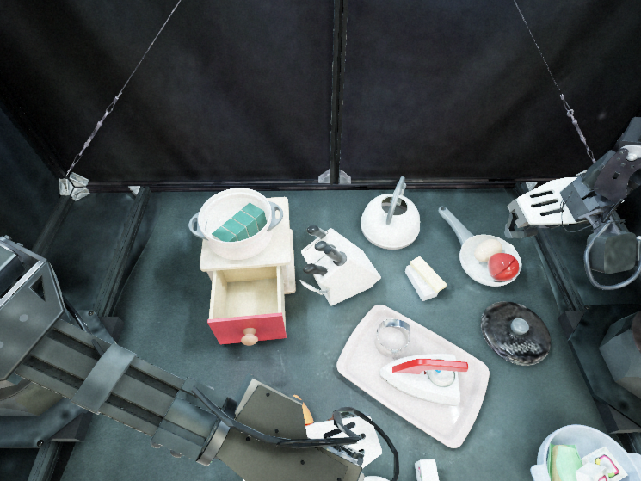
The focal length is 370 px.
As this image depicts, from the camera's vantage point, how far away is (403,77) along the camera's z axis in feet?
2.19

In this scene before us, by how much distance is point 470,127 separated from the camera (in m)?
0.76

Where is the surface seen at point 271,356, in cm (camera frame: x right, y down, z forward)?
(-8.3, 19.6, 62.8)

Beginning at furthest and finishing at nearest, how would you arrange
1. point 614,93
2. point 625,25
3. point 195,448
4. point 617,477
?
point 614,93 > point 625,25 > point 617,477 > point 195,448

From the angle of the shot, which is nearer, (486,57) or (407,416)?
(407,416)

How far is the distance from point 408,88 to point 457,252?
0.34 m

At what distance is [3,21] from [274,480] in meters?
0.77

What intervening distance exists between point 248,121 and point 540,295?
65.5cm

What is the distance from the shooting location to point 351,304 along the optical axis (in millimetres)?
686

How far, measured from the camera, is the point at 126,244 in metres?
0.74

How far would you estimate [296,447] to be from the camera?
10.51 inches

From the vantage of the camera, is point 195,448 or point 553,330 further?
point 553,330

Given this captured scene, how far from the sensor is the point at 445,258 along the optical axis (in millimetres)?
746

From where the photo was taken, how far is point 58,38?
1.998 feet

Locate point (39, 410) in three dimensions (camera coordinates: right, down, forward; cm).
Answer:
(-39.7, 23.9, 52.8)

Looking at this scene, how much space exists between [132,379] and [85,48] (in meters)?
0.61

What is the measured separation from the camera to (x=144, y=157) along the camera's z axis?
81.0 cm
